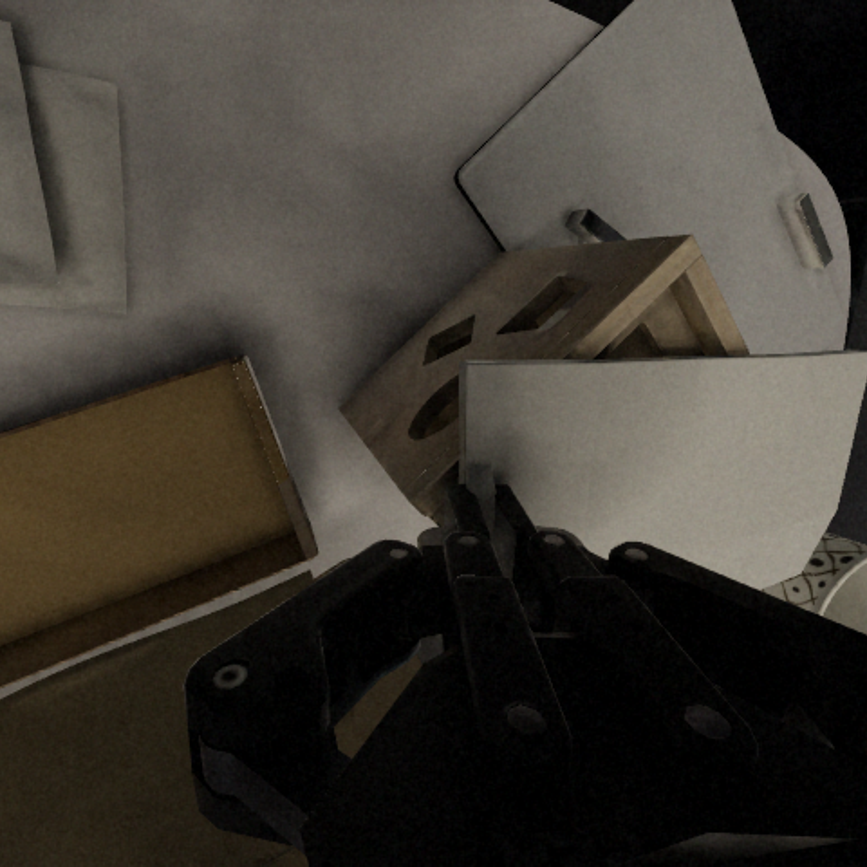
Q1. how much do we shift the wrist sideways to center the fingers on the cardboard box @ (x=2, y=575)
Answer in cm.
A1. left by 24.4

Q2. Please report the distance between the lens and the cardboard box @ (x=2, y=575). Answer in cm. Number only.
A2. 27.4

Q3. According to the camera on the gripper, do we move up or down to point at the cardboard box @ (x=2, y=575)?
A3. down

